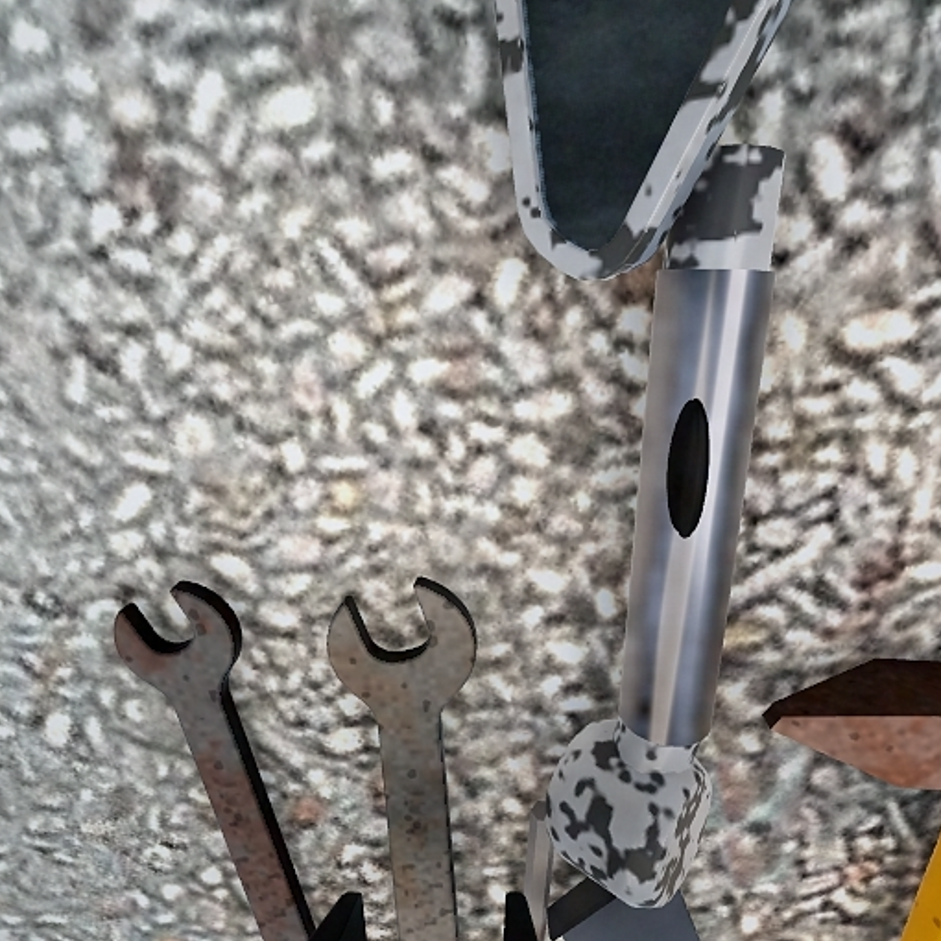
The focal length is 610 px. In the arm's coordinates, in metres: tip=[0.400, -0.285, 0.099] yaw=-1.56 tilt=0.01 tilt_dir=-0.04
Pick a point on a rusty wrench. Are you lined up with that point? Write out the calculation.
Rusty wrench: pixel (430, 929)
Spot straight below the gripper: (444, 853)
Offset right in the picture ≈ -0.003 m
Offset up in the picture ≈ -0.021 m
Picture right, in the arm's axes = (cos(yaw), sin(yaw)) = (cos(-1.56), sin(-1.56)) = (0.011, -1.000)
Picture up, in the arm's axes = (-sin(yaw), cos(yaw)) = (1.000, 0.011)
Move = offset right × picture right + offset up × picture up = -0.003 × (0.011, -1.000) + (-0.021) × (1.000, 0.011) = (-0.021, 0.003) m
Target = tip + move = (0.400, -0.285) + (-0.021, 0.003) = (0.379, -0.282) m
Distance to move = √((-0.021)² + 0.003²) = 0.021 m
Lined up (within 0.02 m)? 0.021 ≥ 0.02, so no
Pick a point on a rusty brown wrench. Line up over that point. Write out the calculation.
Rusty brown wrench: pixel (266, 877)
Spot straight below the gripper: (444, 853)
Offset right in the picture ≈ -0.037 m
Offset up in the picture ≈ -0.007 m
Picture right, in the arm's axes = (cos(yaw), sin(yaw)) = (cos(-1.56), sin(-1.56)) = (0.011, -1.000)
Picture up, in the arm's axes = (-sin(yaw), cos(yaw)) = (1.000, 0.011)
Move = offset right × picture right + offset up × picture up = -0.037 × (0.011, -1.000) + (-0.007) × (1.000, 0.011) = (-0.007, 0.037) m
Target = tip + move = (0.400, -0.285) + (-0.007, 0.037) = (0.393, -0.248) m
Distance to move = √((-0.007)² + 0.037²) = 0.038 m
Lined up to begin with (within 0.02 m)? 0.038 ≥ 0.02, so no
